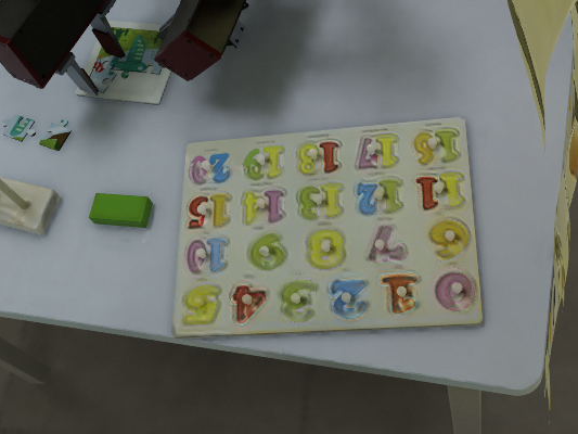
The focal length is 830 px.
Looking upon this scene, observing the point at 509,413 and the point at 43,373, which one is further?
the point at 43,373

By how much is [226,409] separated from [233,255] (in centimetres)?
77.8

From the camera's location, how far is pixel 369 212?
2.626 feet

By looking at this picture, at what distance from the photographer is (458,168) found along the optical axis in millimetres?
801

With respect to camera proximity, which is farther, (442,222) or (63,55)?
(63,55)

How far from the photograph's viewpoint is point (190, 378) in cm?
156.0

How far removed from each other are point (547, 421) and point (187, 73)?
918 mm

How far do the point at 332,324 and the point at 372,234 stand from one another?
0.096 metres

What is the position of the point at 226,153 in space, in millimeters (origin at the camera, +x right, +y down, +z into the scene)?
(-66, -66, 863)

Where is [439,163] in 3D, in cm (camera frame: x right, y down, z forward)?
(14.6, -5.2, 80.8)

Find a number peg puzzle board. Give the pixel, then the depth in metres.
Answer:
(419, 224), 0.785 metres

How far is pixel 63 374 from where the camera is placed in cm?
161.7

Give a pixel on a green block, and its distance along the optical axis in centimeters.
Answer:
[121,211], 84.9 centimeters

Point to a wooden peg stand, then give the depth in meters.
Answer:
[36,208], 0.871 meters

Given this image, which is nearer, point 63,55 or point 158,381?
point 63,55

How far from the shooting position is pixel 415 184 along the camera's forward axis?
80.3 centimetres

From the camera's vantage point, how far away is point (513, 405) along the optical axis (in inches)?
55.89

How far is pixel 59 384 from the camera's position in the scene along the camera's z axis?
160.9cm

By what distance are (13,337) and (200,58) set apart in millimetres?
1073

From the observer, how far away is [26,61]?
0.797 m
